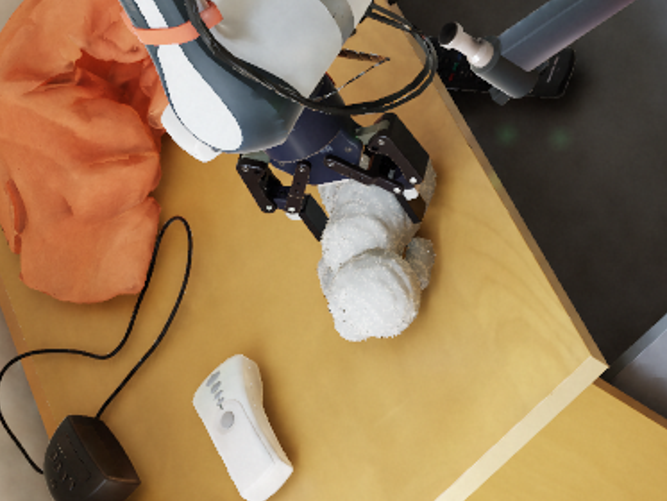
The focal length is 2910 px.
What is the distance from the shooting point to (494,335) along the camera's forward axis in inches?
88.47

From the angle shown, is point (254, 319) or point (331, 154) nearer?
point (331, 154)

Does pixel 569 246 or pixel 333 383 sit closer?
pixel 333 383

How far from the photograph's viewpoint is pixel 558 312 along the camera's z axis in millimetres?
2211

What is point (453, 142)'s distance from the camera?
7.772 feet

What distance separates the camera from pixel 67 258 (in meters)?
2.61

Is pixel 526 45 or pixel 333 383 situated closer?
pixel 526 45

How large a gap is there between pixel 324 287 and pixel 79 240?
0.34 meters

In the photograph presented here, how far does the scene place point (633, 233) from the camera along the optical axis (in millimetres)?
2524

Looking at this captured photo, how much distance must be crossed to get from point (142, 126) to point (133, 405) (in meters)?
0.26

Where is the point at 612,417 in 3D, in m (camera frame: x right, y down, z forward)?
(0.213, 0.128, 2.224)

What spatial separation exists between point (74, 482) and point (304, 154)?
1.280 ft

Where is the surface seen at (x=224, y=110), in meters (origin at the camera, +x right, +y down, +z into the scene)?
(-0.077, -0.099, 2.046)

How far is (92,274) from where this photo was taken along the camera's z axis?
2576 mm

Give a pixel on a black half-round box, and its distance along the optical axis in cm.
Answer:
(81, 453), 246.1 cm

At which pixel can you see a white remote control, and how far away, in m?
[249,433], 2.343 m

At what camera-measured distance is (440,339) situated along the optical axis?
2285 millimetres

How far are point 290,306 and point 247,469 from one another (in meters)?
0.16

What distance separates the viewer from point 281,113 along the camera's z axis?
205.4cm
